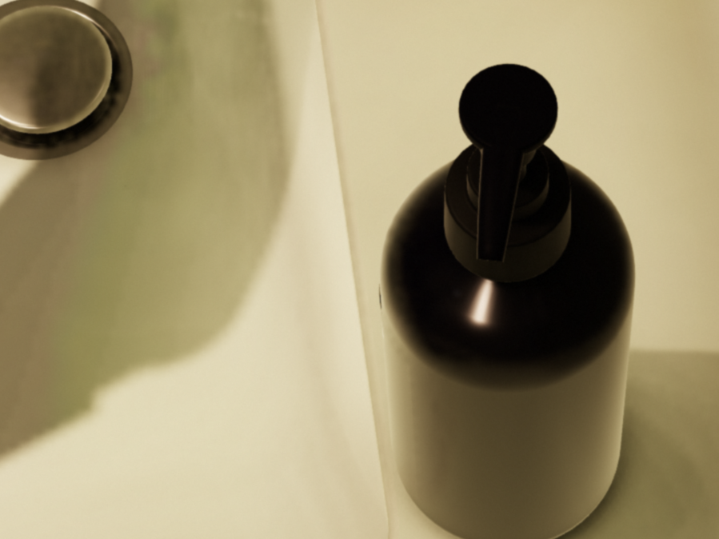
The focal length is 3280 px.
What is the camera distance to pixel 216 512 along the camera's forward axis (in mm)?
1012

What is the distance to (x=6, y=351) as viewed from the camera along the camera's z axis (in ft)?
3.458

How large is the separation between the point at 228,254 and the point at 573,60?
0.188m

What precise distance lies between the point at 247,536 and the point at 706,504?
0.190 meters

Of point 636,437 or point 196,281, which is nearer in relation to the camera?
point 636,437

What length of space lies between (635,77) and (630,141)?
2.0 cm

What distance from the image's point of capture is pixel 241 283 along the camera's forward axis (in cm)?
105.9

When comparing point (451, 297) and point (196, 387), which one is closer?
point (451, 297)

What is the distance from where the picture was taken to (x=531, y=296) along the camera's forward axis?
2.438ft

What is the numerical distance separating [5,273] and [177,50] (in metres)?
0.099

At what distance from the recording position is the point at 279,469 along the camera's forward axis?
1.020 m

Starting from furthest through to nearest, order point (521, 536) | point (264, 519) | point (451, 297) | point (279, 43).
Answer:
point (279, 43)
point (264, 519)
point (521, 536)
point (451, 297)

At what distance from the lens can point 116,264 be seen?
1069mm

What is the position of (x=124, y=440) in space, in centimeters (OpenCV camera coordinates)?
(-7.4, 5.4, 103.6)

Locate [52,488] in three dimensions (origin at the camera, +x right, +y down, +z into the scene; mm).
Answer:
(-96, 68, 1027)

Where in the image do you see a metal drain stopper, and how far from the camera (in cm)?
(80, 70), 110.7 cm

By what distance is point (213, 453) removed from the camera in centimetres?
103.1

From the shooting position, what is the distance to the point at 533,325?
0.744 meters
